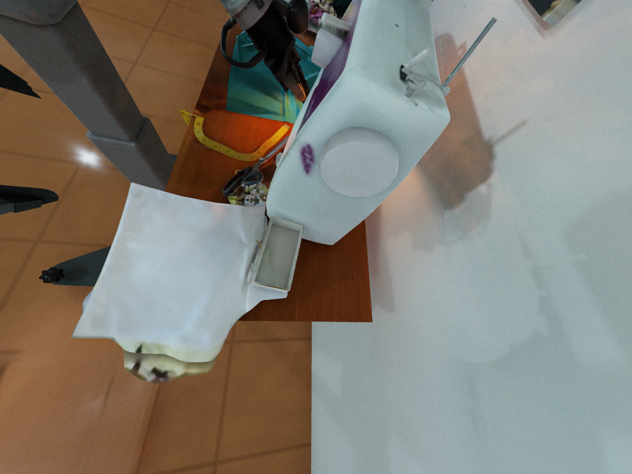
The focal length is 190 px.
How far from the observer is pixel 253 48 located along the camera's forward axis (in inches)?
22.59

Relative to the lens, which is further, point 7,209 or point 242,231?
point 242,231

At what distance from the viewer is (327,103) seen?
6.42 inches

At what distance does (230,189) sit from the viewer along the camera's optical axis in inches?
14.15

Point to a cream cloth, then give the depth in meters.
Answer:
(173, 370), 0.245 meters

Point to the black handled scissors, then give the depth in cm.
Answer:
(249,176), 38.1 cm

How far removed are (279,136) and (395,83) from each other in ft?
1.30

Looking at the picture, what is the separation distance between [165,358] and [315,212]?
10.95 inches

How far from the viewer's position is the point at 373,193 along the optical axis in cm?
21.2

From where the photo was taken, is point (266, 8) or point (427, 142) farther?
point (266, 8)

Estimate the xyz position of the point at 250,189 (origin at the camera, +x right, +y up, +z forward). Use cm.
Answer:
(-12.7, 9.3, 37.3)

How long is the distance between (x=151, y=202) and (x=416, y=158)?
1.211ft

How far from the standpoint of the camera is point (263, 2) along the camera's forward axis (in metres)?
0.31

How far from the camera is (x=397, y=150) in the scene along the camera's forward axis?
178mm

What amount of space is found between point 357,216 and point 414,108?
15.5 centimetres

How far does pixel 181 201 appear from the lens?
0.32 m

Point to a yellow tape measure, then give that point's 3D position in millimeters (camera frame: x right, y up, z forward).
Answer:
(219, 149), at (-213, 194, 422)

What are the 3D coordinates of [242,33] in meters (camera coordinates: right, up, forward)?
(-0.221, 0.614, 0.579)

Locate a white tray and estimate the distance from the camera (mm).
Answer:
(283, 258), 331 mm

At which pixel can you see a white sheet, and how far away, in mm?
(163, 282), 264 mm

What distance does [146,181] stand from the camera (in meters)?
0.68

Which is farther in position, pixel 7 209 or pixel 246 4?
pixel 246 4
